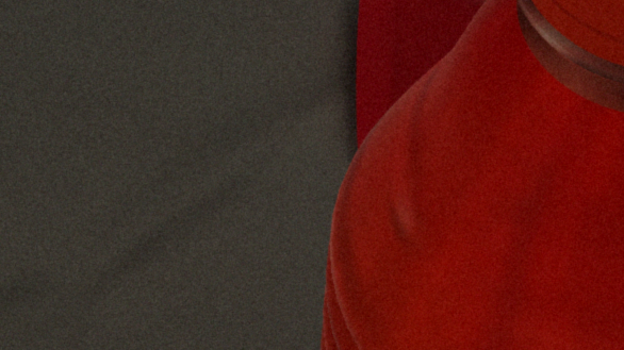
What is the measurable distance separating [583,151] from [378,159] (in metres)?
0.06

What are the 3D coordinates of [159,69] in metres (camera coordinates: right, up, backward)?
(-0.045, 0.031, -0.630)

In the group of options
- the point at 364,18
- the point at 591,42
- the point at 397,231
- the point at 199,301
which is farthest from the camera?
the point at 364,18

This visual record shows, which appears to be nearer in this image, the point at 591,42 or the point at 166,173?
the point at 591,42

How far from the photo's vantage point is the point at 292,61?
24.94 inches

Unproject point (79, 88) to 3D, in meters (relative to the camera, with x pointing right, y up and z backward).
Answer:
(-0.068, 0.025, -0.625)

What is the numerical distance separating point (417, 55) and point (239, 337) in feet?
0.32

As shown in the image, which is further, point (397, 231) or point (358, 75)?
point (358, 75)

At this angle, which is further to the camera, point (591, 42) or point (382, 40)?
point (382, 40)

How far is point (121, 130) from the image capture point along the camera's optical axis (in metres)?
0.62

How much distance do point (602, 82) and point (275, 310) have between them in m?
0.29

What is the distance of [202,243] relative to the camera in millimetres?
596

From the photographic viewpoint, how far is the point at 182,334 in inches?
22.81

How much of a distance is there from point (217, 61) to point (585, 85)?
0.33 m

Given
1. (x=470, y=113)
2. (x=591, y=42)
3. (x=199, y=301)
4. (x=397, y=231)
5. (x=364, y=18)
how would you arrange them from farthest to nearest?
(x=364, y=18)
(x=199, y=301)
(x=397, y=231)
(x=470, y=113)
(x=591, y=42)

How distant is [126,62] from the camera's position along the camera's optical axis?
63.1 cm

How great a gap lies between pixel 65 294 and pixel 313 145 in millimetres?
85

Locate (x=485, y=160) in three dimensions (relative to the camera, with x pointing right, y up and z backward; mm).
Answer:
(26, 2, -326)

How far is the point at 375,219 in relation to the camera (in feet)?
1.17

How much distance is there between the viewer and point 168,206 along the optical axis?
0.60 meters

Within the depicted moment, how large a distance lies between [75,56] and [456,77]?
12.30 inches

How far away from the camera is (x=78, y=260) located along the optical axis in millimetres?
592

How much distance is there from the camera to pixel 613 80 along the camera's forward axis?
0.985 feet
